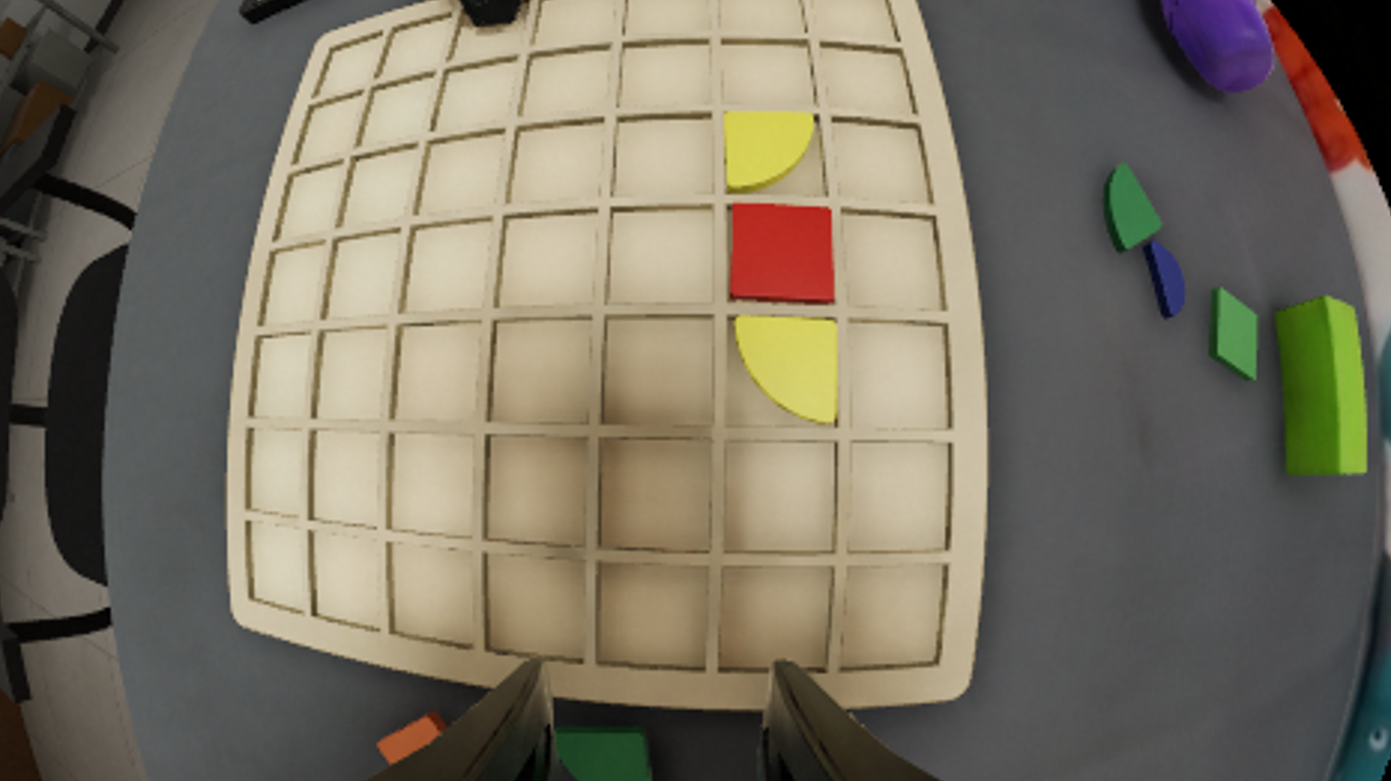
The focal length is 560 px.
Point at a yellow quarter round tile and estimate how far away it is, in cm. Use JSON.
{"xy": [785, 360], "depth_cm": 12.7}
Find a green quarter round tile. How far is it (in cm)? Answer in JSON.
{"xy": [623, 758], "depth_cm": 12.5}
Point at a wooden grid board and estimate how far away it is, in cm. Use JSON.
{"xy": [405, 408], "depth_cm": 14.2}
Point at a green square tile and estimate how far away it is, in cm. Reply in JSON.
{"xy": [1239, 324], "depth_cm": 11.3}
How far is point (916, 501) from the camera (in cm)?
12.5
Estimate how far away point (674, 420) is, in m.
0.133
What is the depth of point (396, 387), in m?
0.142
